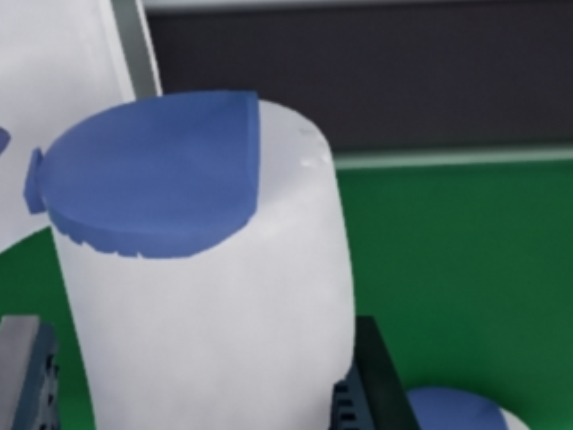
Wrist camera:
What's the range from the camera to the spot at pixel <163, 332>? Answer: 6.2 in
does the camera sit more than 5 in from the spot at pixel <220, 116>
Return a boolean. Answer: True
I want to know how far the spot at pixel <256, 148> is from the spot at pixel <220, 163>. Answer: 0.2 in
